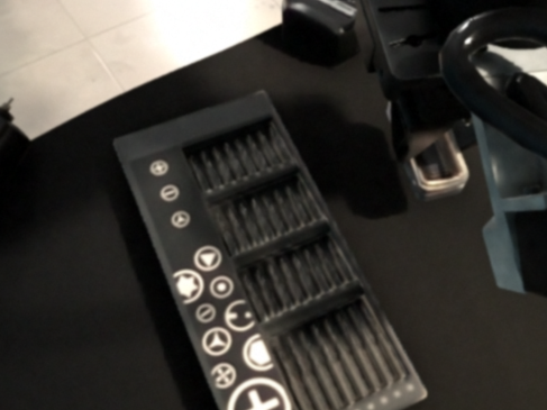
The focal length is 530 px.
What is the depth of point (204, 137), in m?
0.299
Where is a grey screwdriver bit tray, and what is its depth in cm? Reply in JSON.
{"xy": [245, 217], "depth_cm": 28.4}
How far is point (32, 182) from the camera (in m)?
0.304
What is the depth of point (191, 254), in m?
0.270
